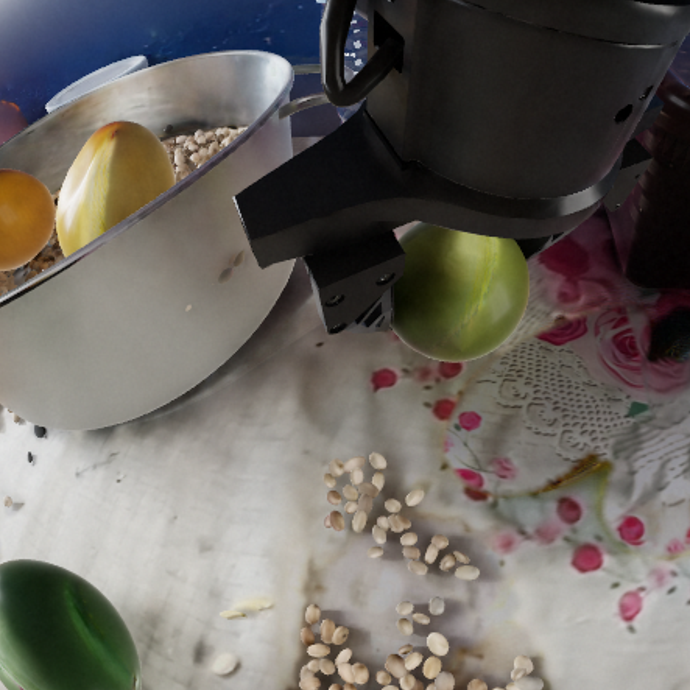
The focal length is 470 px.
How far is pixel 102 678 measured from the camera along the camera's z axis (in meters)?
0.124

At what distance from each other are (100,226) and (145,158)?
36 mm

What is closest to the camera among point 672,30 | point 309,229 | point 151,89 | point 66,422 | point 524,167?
point 672,30

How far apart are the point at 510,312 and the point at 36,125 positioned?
15.37 inches

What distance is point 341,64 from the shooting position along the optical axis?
8.0 centimetres

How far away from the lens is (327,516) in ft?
0.609

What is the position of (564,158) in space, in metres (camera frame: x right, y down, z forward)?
(0.044, -0.038, 0.082)

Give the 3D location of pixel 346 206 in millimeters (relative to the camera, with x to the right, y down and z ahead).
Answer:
(0, -32, 105)

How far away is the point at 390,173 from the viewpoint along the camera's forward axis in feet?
0.346

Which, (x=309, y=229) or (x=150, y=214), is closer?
(x=309, y=229)

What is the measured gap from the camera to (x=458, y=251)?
170mm

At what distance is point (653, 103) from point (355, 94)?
11.6cm

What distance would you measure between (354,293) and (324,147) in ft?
0.132

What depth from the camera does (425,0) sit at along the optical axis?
0.061 meters

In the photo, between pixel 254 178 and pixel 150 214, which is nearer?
pixel 150 214

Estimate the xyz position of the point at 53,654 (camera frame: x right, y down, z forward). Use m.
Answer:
(-0.106, 0.111, 0.119)

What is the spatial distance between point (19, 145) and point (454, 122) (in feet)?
1.266

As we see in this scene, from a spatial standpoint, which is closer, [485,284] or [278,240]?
[278,240]

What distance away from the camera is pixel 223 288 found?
209mm

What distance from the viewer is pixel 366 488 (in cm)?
18.8

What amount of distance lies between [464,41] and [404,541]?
16.7cm

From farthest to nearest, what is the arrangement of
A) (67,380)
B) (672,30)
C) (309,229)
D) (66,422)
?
(66,422) > (67,380) > (309,229) > (672,30)

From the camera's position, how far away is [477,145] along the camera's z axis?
8.5cm
